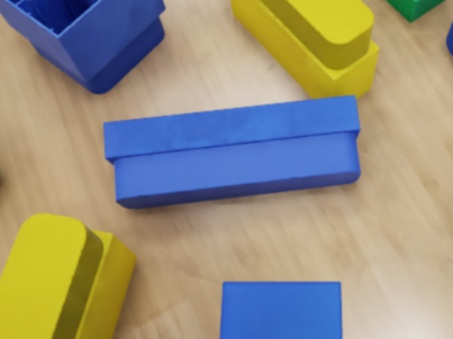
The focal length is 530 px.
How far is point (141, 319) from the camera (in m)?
0.262
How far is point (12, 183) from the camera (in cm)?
28.9
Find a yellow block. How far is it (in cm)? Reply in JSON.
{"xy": [32, 324], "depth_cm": 20.3}
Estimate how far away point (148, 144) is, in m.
0.262
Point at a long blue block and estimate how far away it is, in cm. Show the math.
Pixel: (180, 167)
Edges: (113, 166), (356, 139)
Size in pixels = √((356 - 113)² + (166 - 139)²) = 244 px
Actual size ≈ 12.0 cm
Depth = focal length · actual size / size in pixels = 530 · 12.0 / 244 = 26.1 cm
